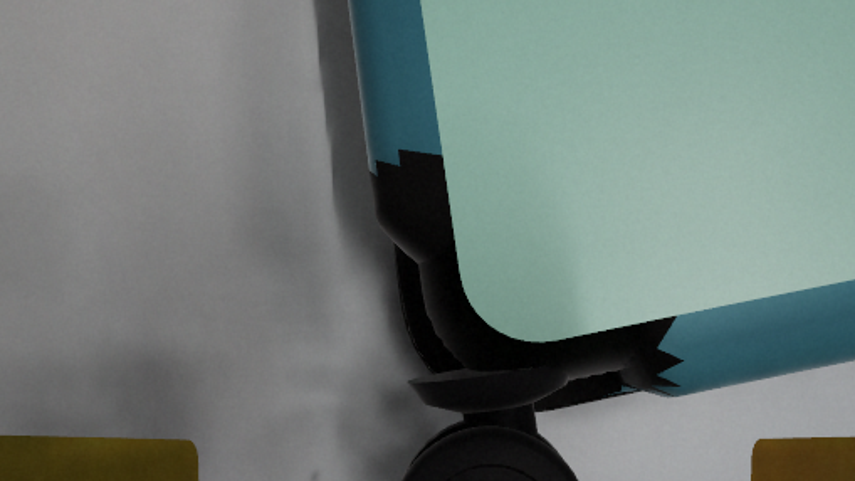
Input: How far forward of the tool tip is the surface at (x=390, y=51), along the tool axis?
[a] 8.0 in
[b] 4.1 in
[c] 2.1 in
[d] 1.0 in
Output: b
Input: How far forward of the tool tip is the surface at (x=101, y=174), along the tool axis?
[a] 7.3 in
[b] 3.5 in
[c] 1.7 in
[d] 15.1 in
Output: a
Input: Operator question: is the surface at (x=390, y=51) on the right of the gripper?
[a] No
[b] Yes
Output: a
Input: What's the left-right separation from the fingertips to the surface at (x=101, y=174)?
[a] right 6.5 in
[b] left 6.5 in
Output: b
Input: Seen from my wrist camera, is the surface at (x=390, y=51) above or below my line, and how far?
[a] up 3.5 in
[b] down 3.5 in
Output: a
